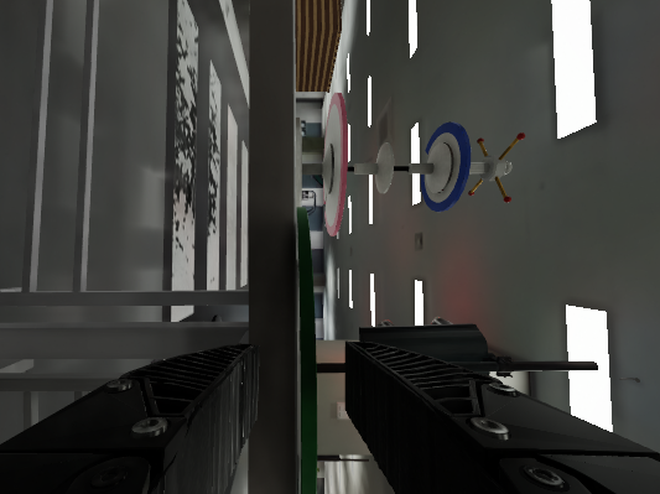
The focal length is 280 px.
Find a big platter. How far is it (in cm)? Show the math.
Location: (339, 199)
Opposite edges: (333, 236), (337, 92)
Apparent size = √((337 − 333)² + (236 − 92)²) = 144 px
True size ≈ 20.3 cm
Distance = focal length × true size / apparent size = 280 × 20.3 / 144 = 39.5 cm
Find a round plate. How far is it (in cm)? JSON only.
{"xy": [461, 165], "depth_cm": 40.4}
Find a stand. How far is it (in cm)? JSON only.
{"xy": [434, 173], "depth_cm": 45.5}
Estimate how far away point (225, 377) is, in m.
0.068
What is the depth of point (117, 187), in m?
1.206
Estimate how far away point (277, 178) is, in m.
0.147
